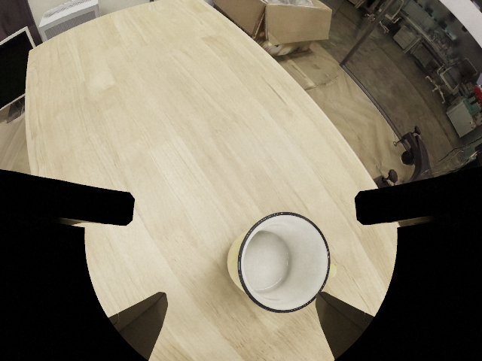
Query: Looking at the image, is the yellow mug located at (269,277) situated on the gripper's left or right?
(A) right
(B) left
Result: A
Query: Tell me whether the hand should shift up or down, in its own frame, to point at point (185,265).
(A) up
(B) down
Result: B
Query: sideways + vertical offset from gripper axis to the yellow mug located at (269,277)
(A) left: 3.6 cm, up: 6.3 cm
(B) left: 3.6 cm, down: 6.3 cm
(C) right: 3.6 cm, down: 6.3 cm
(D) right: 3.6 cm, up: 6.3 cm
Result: C
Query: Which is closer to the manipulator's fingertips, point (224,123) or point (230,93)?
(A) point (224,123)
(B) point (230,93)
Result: A
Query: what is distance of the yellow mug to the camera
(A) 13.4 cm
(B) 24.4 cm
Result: B
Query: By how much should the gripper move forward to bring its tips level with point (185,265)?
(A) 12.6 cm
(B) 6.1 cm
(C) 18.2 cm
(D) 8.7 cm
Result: A
